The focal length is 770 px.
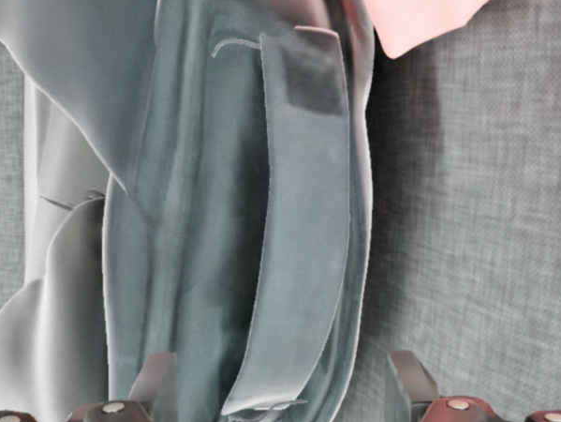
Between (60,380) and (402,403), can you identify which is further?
(60,380)

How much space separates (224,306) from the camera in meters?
0.303

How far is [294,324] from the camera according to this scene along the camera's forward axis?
0.279 m

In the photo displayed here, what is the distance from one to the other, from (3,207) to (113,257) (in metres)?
0.415

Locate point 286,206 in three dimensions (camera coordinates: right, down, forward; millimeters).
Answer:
(2, -1, 264)

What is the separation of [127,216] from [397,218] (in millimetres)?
125

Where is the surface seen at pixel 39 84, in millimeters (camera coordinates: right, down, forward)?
(-109, -57, 349)

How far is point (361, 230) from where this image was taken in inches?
12.09

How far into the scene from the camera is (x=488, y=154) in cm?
29.5

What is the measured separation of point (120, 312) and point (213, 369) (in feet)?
0.141

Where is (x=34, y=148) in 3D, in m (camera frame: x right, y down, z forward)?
(-0.195, -0.049, 0.610)

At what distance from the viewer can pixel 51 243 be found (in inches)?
14.11

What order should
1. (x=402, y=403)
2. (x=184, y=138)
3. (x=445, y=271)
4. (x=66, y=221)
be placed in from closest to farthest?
1. (x=402, y=403)
2. (x=184, y=138)
3. (x=445, y=271)
4. (x=66, y=221)

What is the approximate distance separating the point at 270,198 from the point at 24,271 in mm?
466

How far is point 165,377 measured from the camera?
0.174m

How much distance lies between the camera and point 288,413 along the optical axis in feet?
1.092

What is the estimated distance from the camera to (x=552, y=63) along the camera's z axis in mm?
266

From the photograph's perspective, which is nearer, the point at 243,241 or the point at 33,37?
the point at 243,241

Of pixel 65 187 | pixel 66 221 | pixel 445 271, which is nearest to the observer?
pixel 445 271

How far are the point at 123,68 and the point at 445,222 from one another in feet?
0.474

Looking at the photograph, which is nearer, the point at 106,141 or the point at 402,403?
the point at 402,403

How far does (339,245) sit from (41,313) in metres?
0.193

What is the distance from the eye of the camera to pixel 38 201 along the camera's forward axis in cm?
57.8
